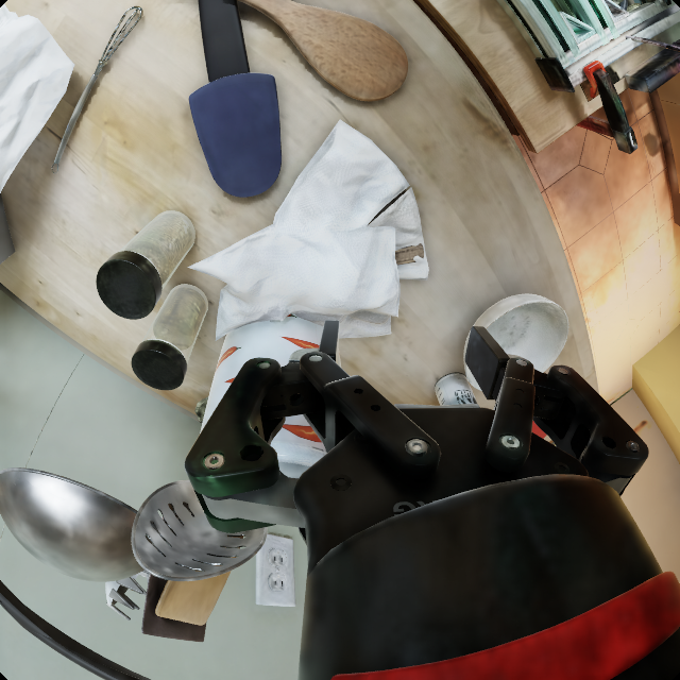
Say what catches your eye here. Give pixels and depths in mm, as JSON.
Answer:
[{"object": "small clear jar", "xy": [167, 252], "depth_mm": 219}, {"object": "crumpled white sheet", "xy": [302, 260], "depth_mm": 264}, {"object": "slotted metal spoon", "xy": [164, 557], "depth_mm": 95}, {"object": "blue spatula", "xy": [245, 112], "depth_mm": 206}, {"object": "wooden spoon", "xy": [343, 64], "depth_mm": 183}, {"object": "spice jar", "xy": [186, 315], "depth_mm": 278}]

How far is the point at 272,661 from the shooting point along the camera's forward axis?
0.279 metres

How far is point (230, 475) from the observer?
70 mm

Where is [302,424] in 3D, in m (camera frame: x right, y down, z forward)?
(-0.028, 0.062, 0.234)

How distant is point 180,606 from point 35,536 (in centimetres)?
11.8

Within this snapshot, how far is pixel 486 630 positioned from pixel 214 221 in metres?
0.314

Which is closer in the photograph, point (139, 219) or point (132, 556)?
point (132, 556)

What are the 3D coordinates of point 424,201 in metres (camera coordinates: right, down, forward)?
(0.077, -0.127, 0.275)

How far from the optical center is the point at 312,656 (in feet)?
0.109

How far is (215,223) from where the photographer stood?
0.273 m

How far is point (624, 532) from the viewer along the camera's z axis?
0.097 feet

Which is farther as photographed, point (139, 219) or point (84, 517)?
point (139, 219)

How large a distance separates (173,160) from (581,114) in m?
0.444

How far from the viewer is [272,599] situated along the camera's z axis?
348 millimetres

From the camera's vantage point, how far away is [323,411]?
12.8cm

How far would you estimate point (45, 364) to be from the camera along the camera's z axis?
297mm

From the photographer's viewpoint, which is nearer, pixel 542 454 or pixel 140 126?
pixel 542 454

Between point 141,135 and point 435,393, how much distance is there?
47.1cm
